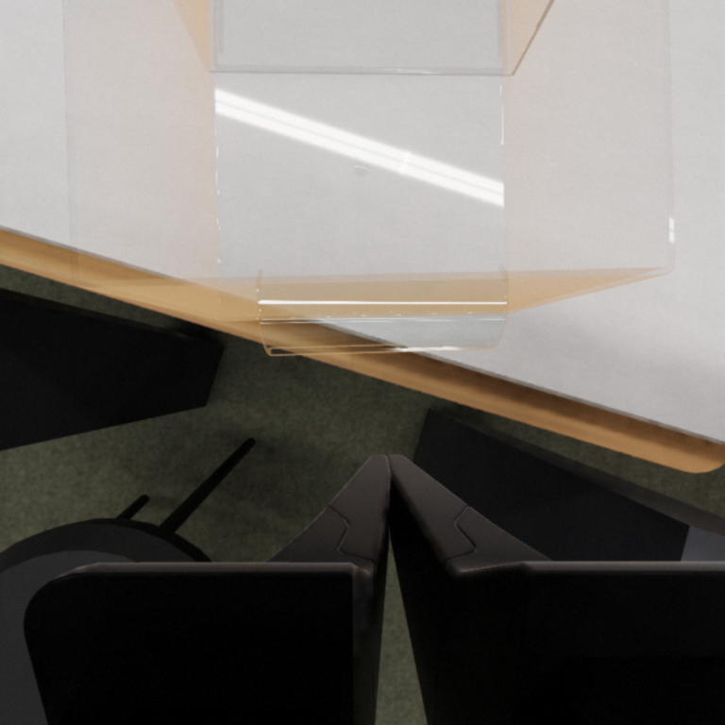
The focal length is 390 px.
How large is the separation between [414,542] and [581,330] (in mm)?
170

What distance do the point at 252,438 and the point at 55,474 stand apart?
44.0 centimetres

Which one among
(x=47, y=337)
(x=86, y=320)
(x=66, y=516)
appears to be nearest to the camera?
(x=47, y=337)

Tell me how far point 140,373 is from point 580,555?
1.857 ft

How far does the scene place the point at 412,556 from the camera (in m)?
0.07

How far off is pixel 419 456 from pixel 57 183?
2.456 feet

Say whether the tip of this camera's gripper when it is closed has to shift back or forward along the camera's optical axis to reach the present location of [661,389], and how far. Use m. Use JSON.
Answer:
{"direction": "forward", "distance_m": 0.091}

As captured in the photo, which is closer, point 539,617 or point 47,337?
point 539,617

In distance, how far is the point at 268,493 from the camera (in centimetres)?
87.1

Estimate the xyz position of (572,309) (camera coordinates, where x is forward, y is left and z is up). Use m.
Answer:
(0.199, -0.107, 0.027)

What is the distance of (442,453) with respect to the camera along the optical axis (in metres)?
0.67

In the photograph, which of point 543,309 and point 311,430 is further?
point 311,430

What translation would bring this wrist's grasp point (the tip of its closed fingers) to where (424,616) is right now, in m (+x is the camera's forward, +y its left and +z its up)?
(-0.041, -0.004, -0.013)

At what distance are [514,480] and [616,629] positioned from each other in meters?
0.40

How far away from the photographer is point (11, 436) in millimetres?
371

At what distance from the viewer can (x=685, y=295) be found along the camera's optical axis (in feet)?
0.66

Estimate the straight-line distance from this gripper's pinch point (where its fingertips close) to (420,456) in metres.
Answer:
0.74

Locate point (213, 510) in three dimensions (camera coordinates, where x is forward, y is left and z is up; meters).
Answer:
(0.867, 0.331, -0.328)

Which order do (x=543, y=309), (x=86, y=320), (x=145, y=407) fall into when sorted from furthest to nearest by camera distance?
(x=145, y=407)
(x=86, y=320)
(x=543, y=309)

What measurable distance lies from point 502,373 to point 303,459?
2.426 feet

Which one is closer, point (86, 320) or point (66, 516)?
point (86, 320)

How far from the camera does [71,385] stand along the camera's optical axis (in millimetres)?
430

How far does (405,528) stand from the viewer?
79 mm

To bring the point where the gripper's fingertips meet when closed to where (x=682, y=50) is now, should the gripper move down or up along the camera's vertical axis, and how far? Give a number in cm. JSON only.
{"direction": "up", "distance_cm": 19.4}

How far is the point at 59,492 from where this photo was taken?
0.86 m

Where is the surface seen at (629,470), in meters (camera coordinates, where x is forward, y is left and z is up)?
(0.894, -0.611, -0.248)

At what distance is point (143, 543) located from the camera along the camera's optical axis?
41.6cm
